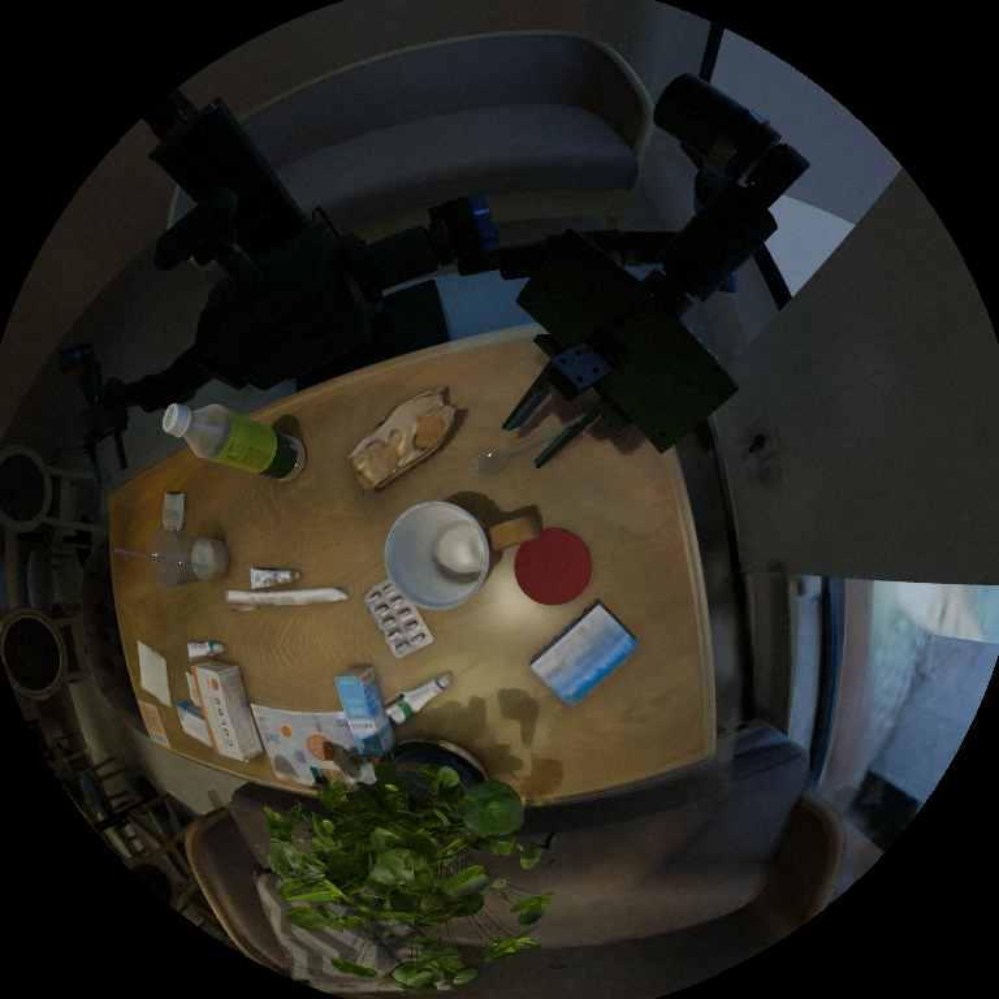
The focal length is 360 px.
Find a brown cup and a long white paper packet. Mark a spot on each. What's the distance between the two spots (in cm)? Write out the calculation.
Brown cup: at (449, 570), depth ≈ 40.2 cm
Long white paper packet: at (316, 597), depth ≈ 41.7 cm
Difference in the image plane ≈ 18.8 cm
Depth difference = 41.7 − 40.2 = 1.5 cm
Distance = √(difference in the image plane² + depth difference²) = √(18.8² + 1.5²) = 18.9 cm
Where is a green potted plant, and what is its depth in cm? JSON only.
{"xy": [436, 804], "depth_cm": 25.8}
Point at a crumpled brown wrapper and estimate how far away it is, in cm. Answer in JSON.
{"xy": [388, 450], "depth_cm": 41.7}
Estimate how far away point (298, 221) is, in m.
0.47
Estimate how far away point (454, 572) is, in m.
0.40
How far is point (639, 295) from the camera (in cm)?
18.9
